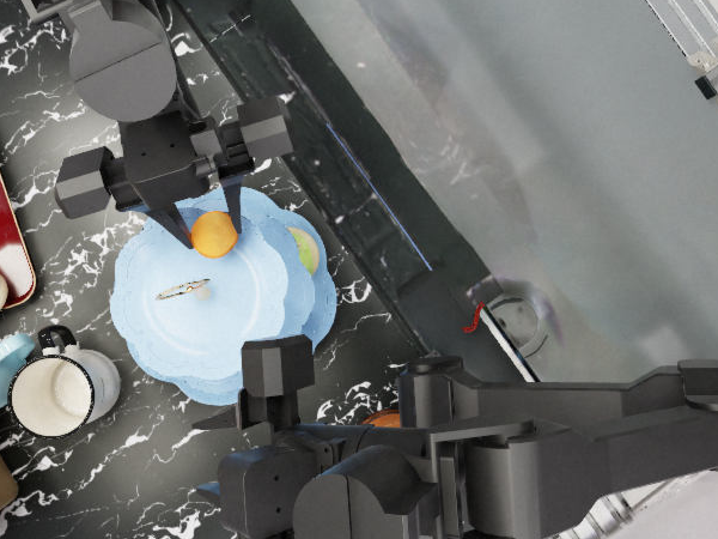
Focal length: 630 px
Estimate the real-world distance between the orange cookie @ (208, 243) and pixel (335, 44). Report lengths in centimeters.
37.7 cm
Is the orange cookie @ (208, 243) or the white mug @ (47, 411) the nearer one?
The orange cookie
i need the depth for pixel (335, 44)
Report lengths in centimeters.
80.0 cm
